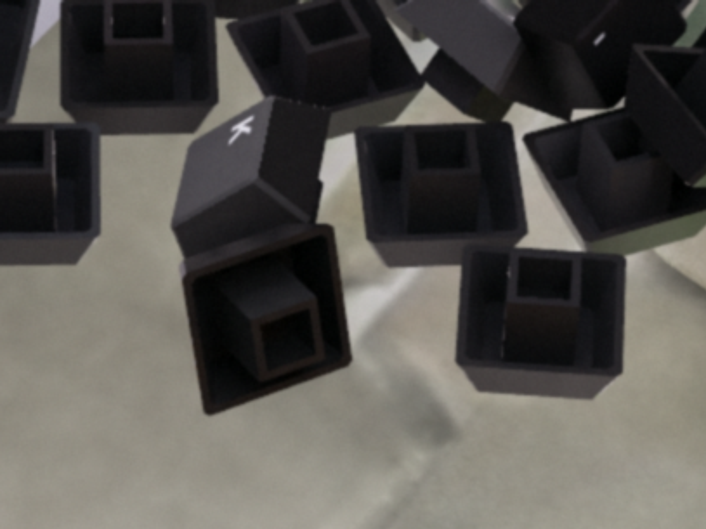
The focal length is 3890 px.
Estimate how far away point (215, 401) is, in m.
0.421
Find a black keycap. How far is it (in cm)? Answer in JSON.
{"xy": [437, 212], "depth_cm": 43.3}
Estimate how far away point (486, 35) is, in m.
0.439
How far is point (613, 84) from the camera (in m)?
0.439
